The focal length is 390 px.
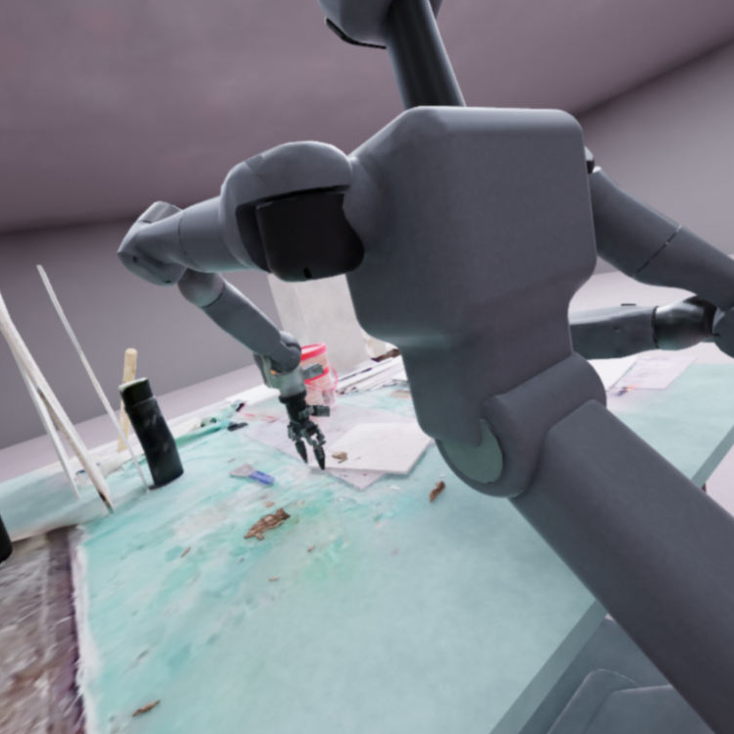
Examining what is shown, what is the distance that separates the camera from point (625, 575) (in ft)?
1.265

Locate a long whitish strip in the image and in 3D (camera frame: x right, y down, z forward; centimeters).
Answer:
(1,317), at (-94.9, -12.9, 102.2)

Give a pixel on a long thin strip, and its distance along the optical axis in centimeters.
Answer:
(43,275), 103.8 centimeters

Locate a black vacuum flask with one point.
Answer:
(160,450)

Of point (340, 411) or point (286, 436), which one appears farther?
point (340, 411)

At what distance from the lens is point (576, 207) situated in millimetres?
467

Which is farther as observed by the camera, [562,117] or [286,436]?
[286,436]

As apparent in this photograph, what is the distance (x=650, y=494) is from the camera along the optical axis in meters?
0.413

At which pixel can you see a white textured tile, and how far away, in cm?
[374,439], 112.6 cm

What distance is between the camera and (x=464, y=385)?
450 mm

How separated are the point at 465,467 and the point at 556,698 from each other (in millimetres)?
572

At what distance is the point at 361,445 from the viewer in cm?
110.8

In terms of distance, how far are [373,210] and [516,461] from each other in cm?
30.7

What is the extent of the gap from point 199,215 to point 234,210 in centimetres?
9.6

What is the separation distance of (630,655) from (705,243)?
0.765m

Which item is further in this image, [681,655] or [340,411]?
[340,411]

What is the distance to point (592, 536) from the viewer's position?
403mm

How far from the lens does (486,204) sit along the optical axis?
0.380 meters

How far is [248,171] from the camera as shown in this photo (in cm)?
35.8

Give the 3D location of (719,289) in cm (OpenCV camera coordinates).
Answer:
(46.8, -10.2, 51.9)

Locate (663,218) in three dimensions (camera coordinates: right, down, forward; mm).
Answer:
(409, -205, 540)
